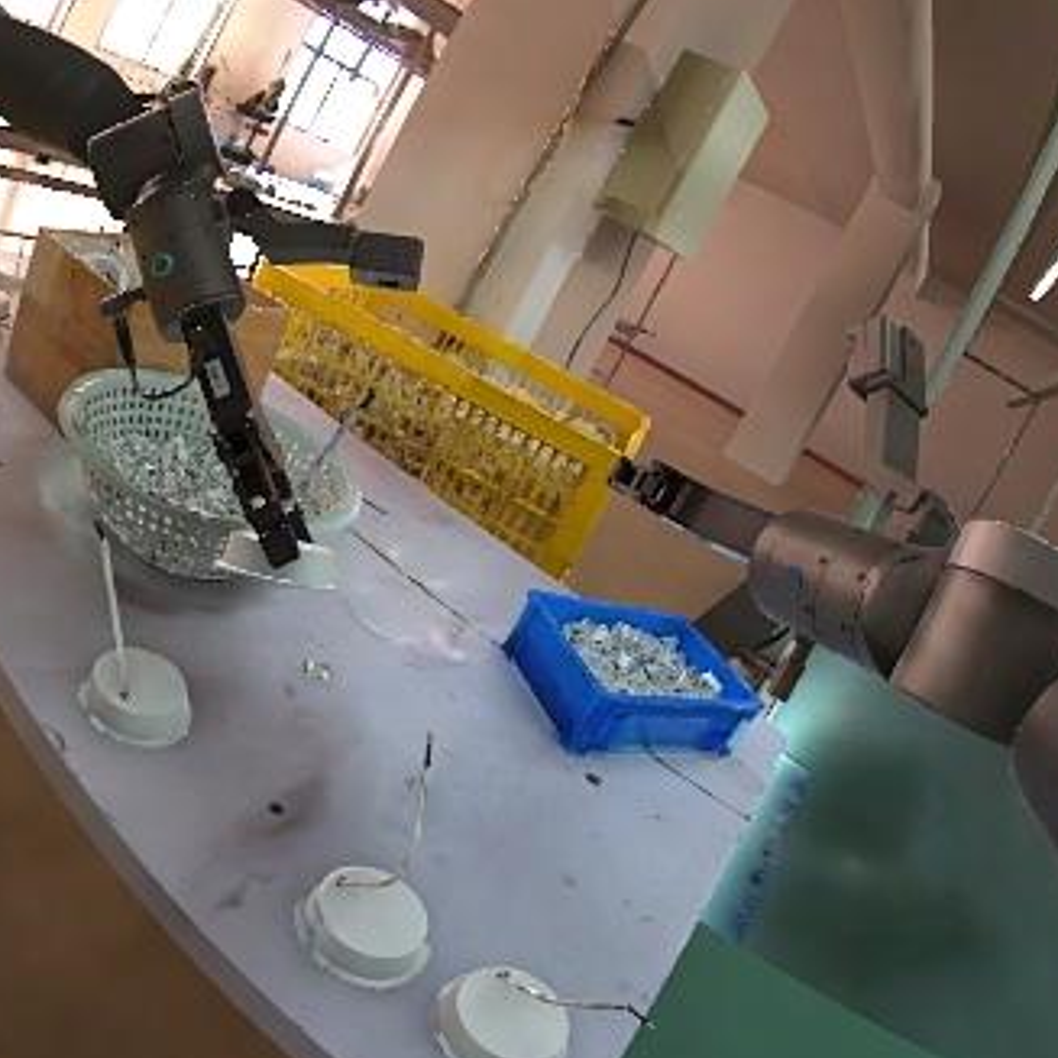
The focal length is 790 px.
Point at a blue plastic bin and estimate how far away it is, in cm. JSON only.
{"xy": [564, 677], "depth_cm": 62.0}
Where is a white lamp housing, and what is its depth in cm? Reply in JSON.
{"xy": [363, 930], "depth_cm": 32.2}
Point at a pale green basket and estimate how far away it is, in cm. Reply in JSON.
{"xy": [82, 441], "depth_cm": 43.2}
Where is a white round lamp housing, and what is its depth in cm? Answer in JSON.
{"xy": [134, 713], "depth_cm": 36.4}
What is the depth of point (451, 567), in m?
0.788
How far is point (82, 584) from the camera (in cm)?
45.3
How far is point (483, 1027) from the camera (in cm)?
30.0
